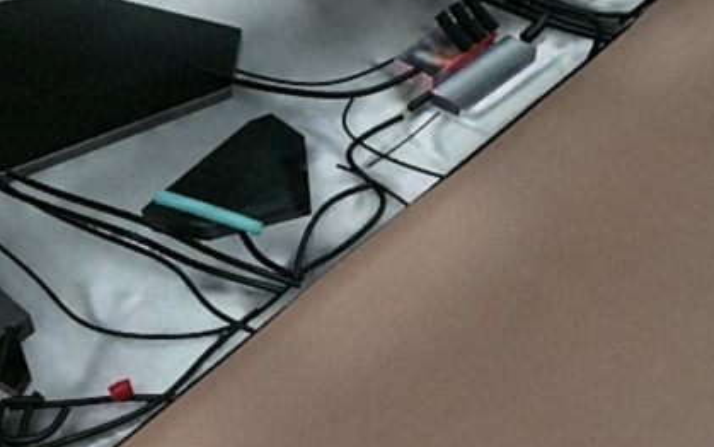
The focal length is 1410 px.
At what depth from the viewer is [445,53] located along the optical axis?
45.15 inches

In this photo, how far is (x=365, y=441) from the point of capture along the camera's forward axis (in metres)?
0.92

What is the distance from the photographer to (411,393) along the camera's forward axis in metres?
0.94

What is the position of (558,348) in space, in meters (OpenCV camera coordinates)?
(0.137, 0.086, 0.965)

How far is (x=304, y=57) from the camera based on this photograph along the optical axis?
3.851 ft

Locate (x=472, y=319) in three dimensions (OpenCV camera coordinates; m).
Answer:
(0.080, 0.067, 0.982)

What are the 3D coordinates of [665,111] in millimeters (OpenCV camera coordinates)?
(239, -86, 1108)

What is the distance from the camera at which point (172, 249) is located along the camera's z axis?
104.3 centimetres

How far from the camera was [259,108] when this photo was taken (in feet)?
3.73

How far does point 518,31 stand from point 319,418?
16.49 inches

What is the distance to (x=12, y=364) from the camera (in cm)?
96.4

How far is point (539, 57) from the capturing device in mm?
1168

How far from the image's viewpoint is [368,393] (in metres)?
0.94

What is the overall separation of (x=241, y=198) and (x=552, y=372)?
267mm
